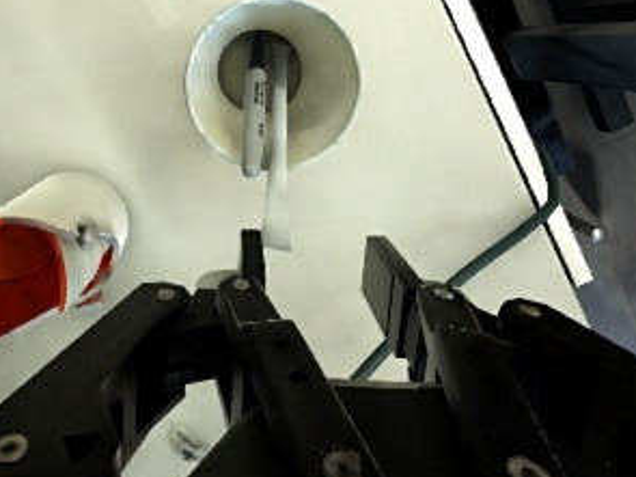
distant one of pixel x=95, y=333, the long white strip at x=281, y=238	The long white strip at x=281, y=238
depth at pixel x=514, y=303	5 inches
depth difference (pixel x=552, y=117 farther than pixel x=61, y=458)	45 inches
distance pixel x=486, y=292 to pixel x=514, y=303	12 inches
